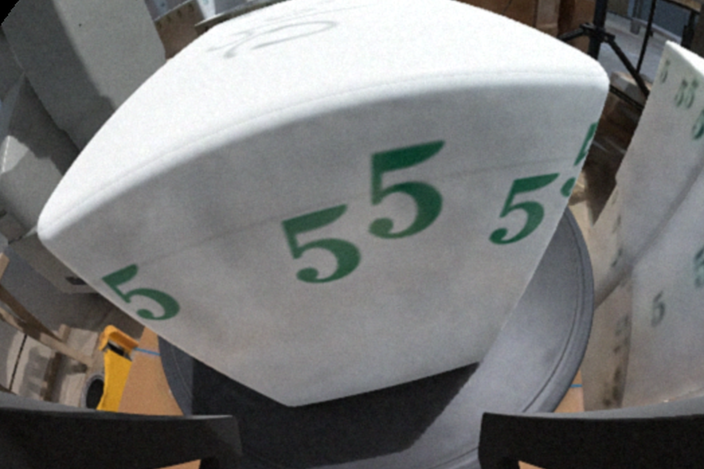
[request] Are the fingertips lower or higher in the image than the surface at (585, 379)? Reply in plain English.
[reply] In the image, the fingertips appear lower than the surface at (585, 379).
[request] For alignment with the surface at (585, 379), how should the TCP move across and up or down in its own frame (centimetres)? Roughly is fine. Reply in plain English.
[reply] To line the gripper up with the surface at (585, 379) in its own frame, it should move 22 cm right and 6 cm down.
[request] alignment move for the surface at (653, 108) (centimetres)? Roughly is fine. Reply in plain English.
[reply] Move 26 cm right and 20 cm up.
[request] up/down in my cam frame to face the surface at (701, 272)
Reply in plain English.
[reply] It has to go up to point at the surface at (701, 272).
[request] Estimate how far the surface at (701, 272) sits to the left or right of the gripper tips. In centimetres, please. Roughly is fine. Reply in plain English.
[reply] Probably 19 cm right.
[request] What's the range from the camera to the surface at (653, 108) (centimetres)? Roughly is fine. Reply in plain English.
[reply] Maybe 18 cm.
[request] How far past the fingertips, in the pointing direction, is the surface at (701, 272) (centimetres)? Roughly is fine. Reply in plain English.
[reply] 3 cm more.
